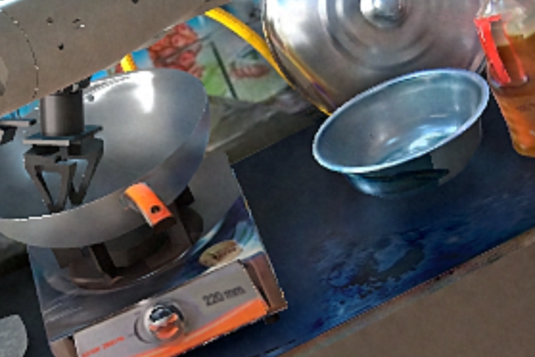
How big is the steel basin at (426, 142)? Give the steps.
Physical span ~ 22.1 cm
Edge pixels: (331, 168), (486, 102)
Apparent span = sqrt((486 - 331)**2 + (168 - 102)**2) = 168 px
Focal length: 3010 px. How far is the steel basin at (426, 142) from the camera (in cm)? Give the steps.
Distance from the camera = focal length * physical span / apparent span = 3010 * 22.1 / 168 = 396.0 cm
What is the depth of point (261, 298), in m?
3.776
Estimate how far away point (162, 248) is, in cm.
389.2
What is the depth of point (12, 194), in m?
3.974
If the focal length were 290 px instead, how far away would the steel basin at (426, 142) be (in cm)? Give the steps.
Distance from the camera = focal length * physical span / apparent span = 290 * 22.1 / 168 = 38.1 cm
